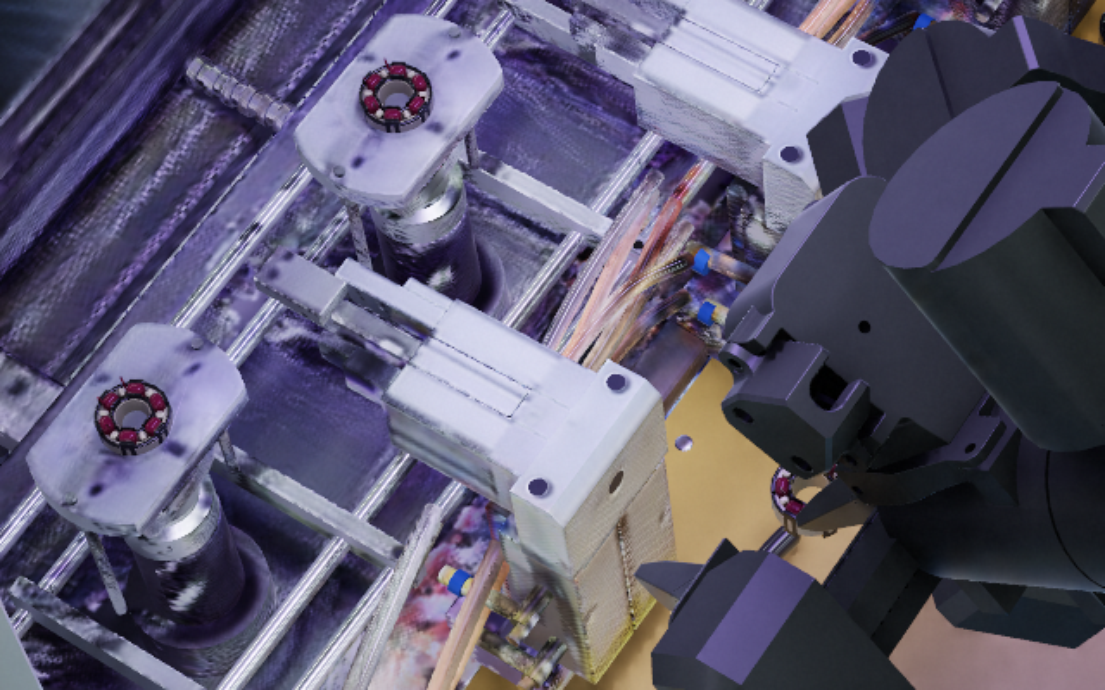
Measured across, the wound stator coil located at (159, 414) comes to 0.03 metres.
